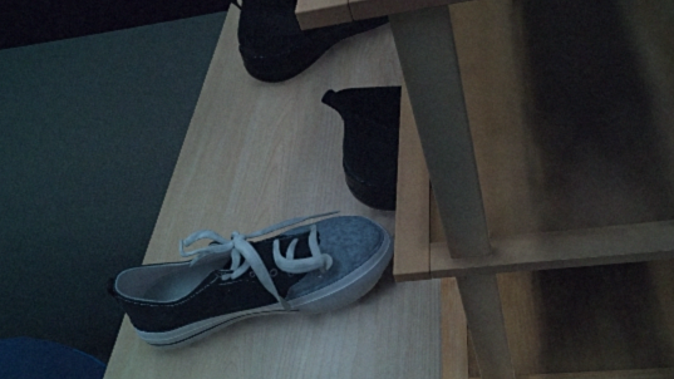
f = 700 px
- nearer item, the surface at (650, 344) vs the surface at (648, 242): surface at (648, 242)
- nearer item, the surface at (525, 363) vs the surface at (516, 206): surface at (516, 206)
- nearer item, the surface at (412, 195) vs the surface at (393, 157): surface at (412, 195)
